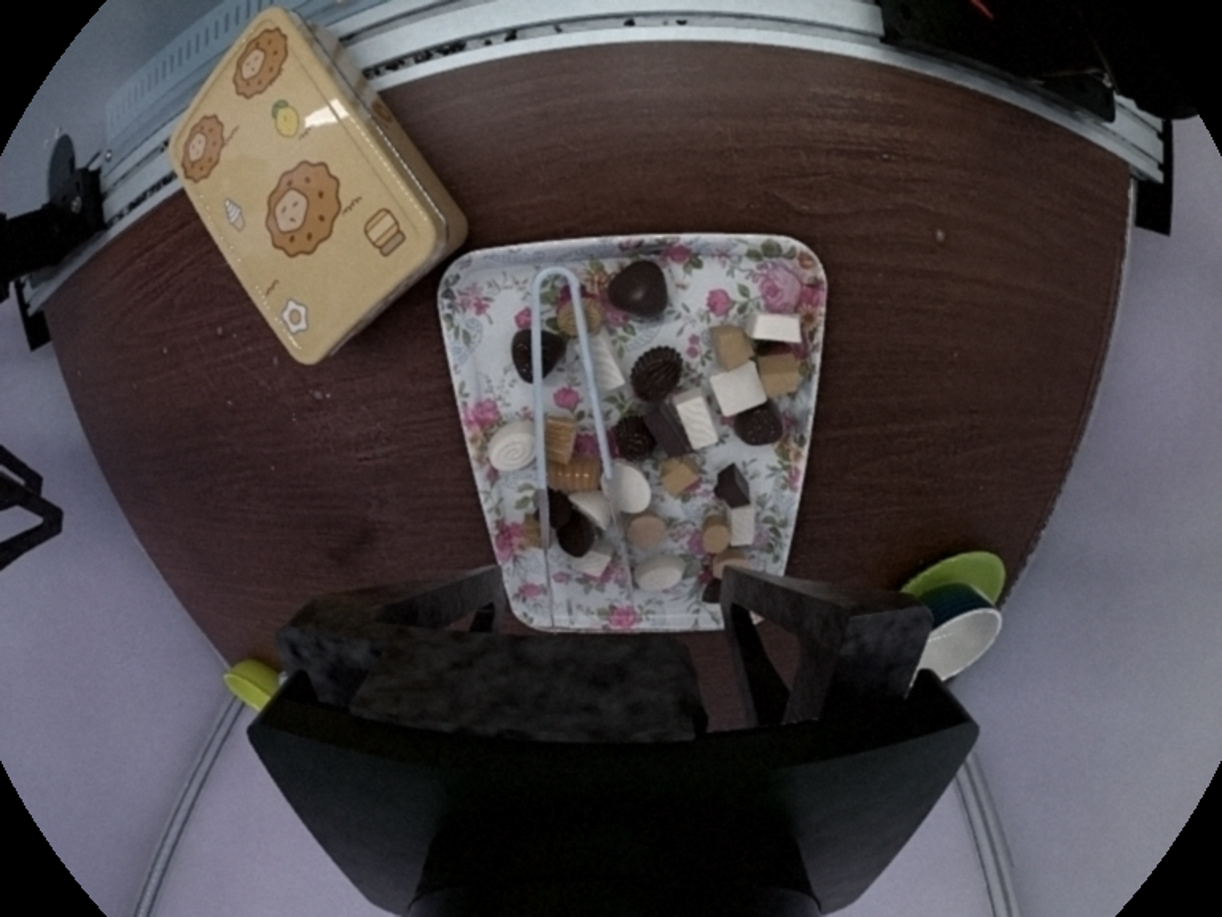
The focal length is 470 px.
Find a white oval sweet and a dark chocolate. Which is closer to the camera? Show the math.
White oval sweet: pixel (649, 578), depth ≈ 34.0 cm
Dark chocolate: pixel (769, 422), depth ≈ 26.6 cm
Depths: 26.6 < 34.0
Closer: dark chocolate
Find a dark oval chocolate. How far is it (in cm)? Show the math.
Position in the image: (665, 373)
Endpoints: (633, 391), (680, 356)
Size in the image = √((680 - 633)² + (391 - 356)²) = 59 px
Real size ≈ 3.4 cm
Distance = focal length · real size / size in the image = 470 · 3.4 / 59 = 27.1 cm
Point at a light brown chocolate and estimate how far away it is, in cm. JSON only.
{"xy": [783, 379], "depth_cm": 24.6}
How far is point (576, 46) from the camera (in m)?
0.181
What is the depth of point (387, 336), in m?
0.271
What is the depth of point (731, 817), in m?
0.042
